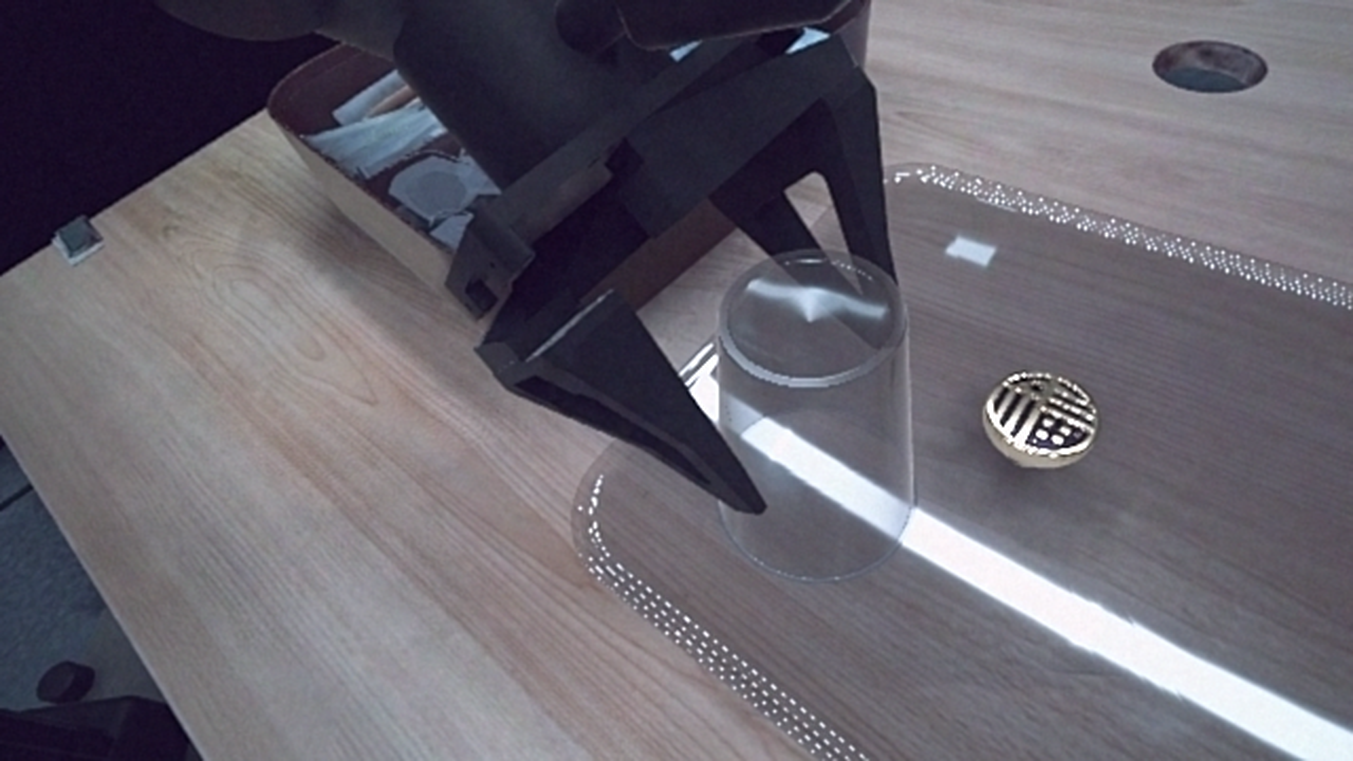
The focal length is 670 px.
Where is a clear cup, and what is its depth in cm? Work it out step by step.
Position in the image: (842, 311)
Endpoints: (716, 418), (910, 412)
Size in the image = √((910 - 716)² + (418 - 412)²) = 194 px
Physical size ≈ 5.3 cm
Depth = focal length · physical size / size in the image = 670 · 5.3 / 194 = 18.3 cm
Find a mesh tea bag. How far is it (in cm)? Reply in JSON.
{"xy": [440, 187], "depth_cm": 30.6}
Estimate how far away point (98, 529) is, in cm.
29.1
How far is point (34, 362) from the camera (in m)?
0.369
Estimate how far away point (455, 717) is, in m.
0.218
